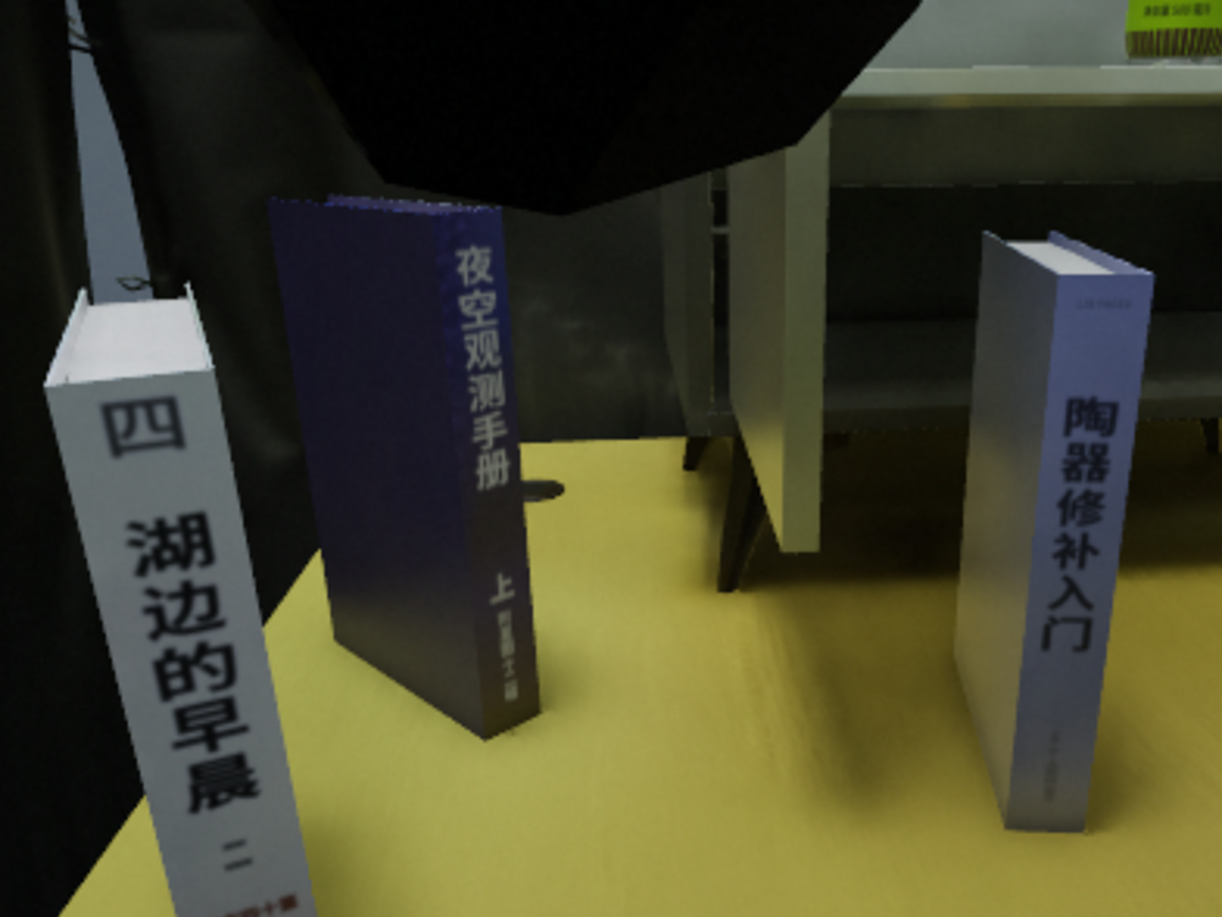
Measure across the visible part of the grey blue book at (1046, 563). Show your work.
True size ≈ 27.0 cm
Endpoints: (1027, 832), (1069, 240)
Size in the image = √((1069 − 1027)² + (832 − 240)²) = 593 px
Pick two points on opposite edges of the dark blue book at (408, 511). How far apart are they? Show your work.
True size ≈ 26.8 cm
Endpoints: (383, 199), (423, 698)
Size in the image = √((423 − 383)² + (698 − 199)²) = 501 px
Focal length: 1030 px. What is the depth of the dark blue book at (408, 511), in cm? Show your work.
Distance = focal length × true size ÷ size in the image = 1030 × 26.8 ÷ 501 = 55.1 cm
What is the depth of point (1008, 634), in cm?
46.3
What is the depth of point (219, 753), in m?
0.28
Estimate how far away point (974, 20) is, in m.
0.86
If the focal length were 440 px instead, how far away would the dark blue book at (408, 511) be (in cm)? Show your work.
Distance = focal length × true size ÷ size in the image = 440 × 26.8 ÷ 501 = 23.5 cm
